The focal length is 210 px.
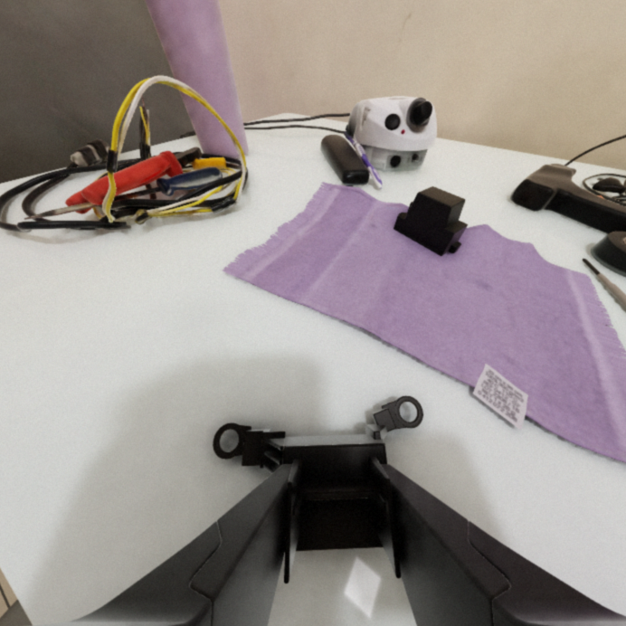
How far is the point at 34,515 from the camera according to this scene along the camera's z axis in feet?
0.36

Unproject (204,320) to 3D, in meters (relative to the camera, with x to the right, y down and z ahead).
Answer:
(-0.083, 0.003, 0.172)

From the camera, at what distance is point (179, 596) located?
0.04 meters

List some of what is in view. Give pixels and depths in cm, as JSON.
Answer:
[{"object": "purple towel", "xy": [501, 308], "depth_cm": 16.9}, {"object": "white rounded machine", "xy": [384, 137], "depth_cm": 30.4}]

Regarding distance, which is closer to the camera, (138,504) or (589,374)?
(138,504)

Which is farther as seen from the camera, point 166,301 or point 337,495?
point 166,301

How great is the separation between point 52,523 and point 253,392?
96 millimetres

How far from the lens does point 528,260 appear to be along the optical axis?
20.0 centimetres

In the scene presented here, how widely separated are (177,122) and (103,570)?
0.79 metres

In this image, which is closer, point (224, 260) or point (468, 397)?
point (468, 397)

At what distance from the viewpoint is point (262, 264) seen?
205 millimetres

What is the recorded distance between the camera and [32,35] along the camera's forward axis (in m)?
0.35

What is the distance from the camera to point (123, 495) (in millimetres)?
113

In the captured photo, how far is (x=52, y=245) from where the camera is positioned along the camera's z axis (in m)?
0.23

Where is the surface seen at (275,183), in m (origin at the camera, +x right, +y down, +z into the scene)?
(-0.056, -0.209, 0.323)

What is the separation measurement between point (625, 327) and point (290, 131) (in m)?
0.66

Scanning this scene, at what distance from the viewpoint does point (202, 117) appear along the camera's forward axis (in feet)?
1.08

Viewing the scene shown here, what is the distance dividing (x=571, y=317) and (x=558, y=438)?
0.11m
